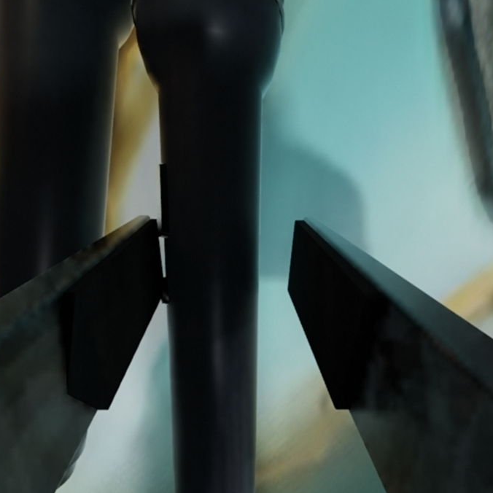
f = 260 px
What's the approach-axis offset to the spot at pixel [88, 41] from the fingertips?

around 1.8 cm

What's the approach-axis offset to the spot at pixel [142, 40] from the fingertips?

around 1.0 cm

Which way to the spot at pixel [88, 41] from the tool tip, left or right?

left

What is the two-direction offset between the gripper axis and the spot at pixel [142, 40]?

left 2.4 cm, then up 6.5 cm

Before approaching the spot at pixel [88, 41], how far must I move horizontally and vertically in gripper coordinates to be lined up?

left 4.4 cm, then up 6.7 cm

